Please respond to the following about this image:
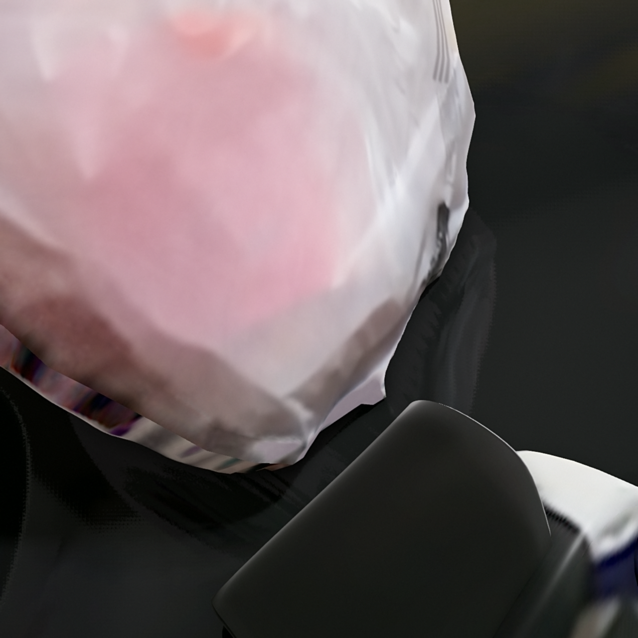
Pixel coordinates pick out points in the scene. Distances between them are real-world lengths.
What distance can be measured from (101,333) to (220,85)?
0.075 metres

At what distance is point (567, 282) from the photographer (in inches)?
9.74

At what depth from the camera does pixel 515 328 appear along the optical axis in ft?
0.788

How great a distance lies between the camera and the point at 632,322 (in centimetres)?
22.7

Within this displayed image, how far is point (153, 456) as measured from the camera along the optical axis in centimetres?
25.1

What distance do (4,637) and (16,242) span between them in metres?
0.130

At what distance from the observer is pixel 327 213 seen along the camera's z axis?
0.189 metres

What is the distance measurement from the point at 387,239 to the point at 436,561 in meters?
0.115

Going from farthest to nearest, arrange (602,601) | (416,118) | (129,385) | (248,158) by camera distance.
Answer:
(416,118), (129,385), (248,158), (602,601)

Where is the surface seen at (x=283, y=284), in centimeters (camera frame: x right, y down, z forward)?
(-1.0, -1.0, 18.8)

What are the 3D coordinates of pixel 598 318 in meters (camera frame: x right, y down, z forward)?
(0.096, 0.000, 0.232)

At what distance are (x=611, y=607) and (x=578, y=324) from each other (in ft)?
0.432

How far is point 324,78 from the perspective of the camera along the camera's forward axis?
183 millimetres

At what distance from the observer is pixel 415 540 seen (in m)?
0.127

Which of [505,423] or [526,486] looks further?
[505,423]

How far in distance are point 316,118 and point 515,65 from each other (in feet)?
0.742

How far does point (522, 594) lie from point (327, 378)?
3.87 inches

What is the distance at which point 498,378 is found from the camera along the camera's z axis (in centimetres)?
22.8

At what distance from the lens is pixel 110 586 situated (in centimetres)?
21.9

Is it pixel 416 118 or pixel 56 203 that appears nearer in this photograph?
pixel 56 203

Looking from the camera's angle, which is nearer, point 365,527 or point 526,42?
point 365,527

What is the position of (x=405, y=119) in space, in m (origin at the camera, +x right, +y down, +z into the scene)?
(0.030, -0.069, 0.235)

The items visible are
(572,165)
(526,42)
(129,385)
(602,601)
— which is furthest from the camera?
(526,42)
